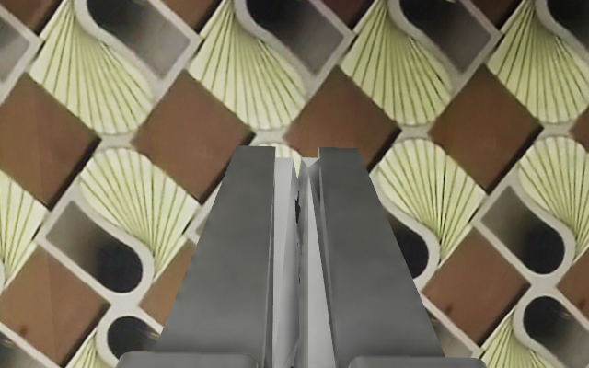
Find the depth of point (446, 219).
1085 mm
Tell me how far into the scene point (457, 209) sits, measured from the camera.
1083 mm
Is point (37, 22) set back farther from the camera than point (498, 359)?
no
Looking at this photo, what's the depth of point (135, 328)?
1078 mm
How far away from the viewer does point (507, 169) sit?
1076 mm
Estimate depth: point (281, 64).
1011 mm
